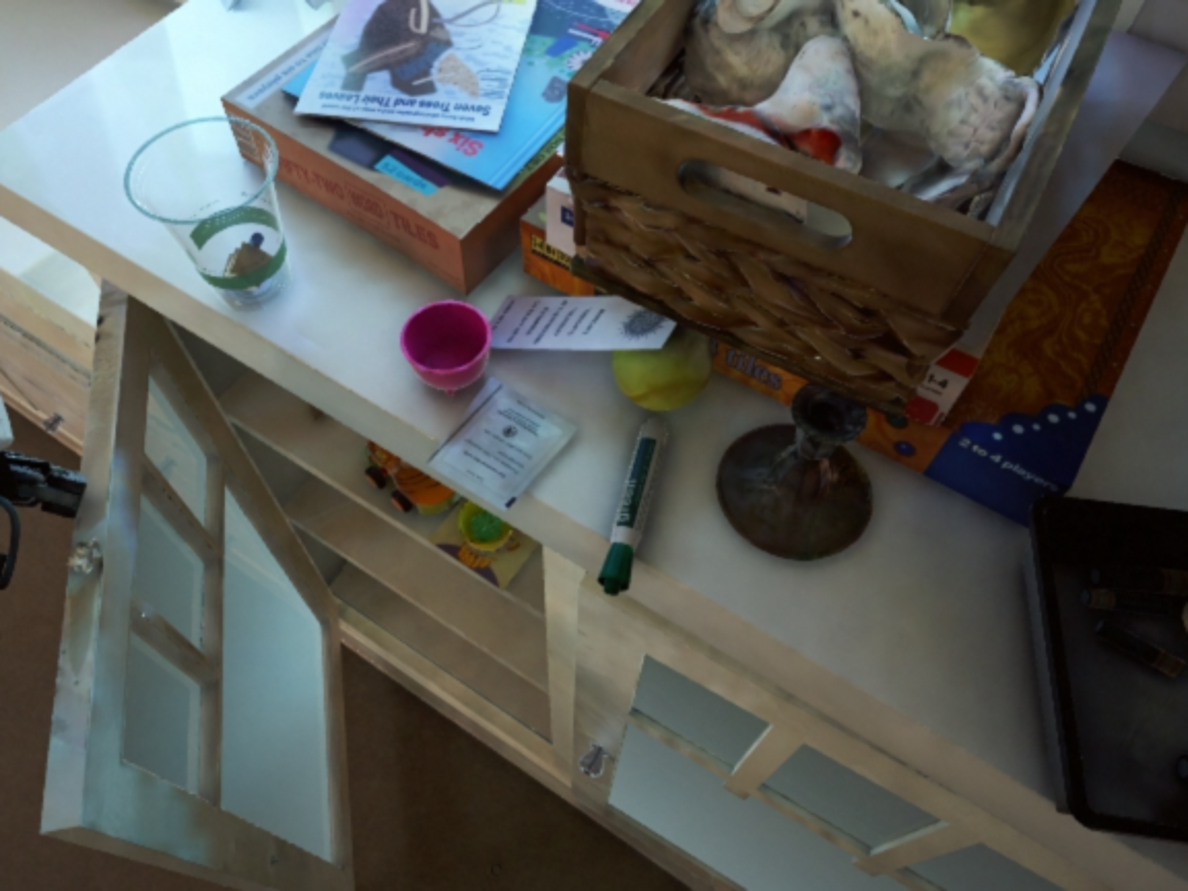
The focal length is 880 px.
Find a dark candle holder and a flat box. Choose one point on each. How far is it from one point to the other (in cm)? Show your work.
Dark candle holder: pixel (770, 502), depth ≈ 52.6 cm
Flat box: pixel (368, 174), depth ≈ 62.0 cm
Offset in the image plane ≈ 34.3 cm
Depth offset = 62.0 - 52.6 = 9.4 cm
Total distance = √(offset in the image plane² + depth offset²) = √(34.3² + 9.4²) = 35.6 cm
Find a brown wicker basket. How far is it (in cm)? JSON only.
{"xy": [652, 215], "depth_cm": 41.0}
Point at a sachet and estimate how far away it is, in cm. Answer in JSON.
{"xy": [502, 421], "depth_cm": 57.3}
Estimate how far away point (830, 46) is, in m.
0.402
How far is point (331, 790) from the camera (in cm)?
130.7
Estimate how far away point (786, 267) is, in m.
0.394
